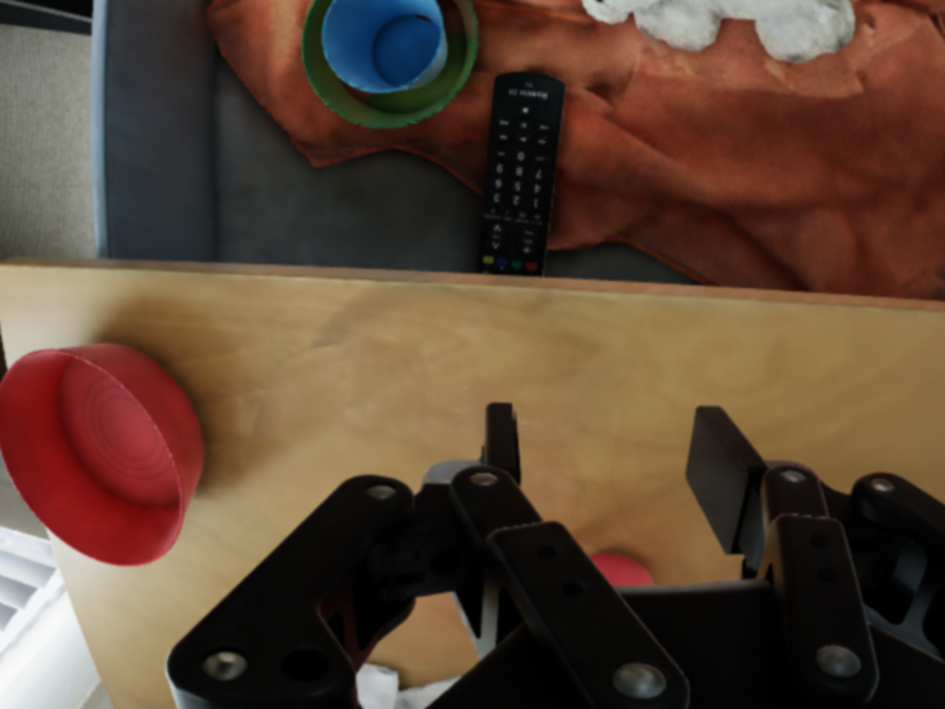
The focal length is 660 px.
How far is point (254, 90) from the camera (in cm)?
47.4
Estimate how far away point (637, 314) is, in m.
0.28
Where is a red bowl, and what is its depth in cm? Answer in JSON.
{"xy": [90, 448], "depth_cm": 33.0}
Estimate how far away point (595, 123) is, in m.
0.45
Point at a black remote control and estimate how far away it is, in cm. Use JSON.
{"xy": [528, 211], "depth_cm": 46.2}
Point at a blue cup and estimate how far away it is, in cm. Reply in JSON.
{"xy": [382, 26], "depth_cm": 44.8}
